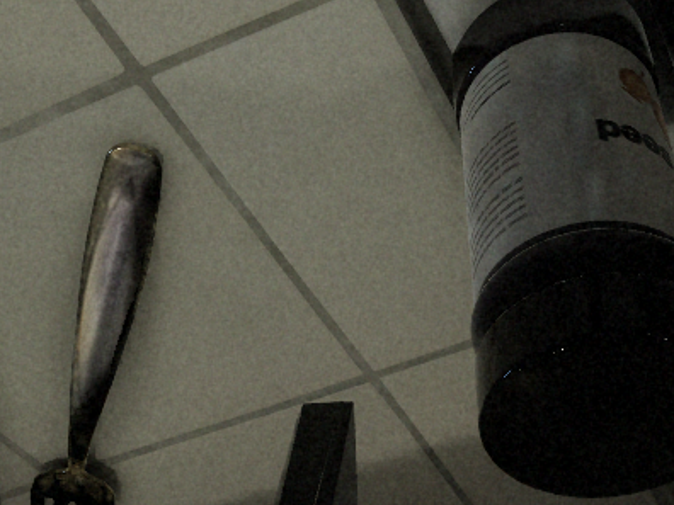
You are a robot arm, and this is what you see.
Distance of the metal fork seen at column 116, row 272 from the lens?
Approximately 300 millimeters.
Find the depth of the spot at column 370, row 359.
Approximately 324 millimeters.
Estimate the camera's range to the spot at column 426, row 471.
Approximately 358 millimeters.
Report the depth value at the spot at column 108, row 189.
Approximately 284 millimeters.
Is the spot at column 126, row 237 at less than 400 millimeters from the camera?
Yes.
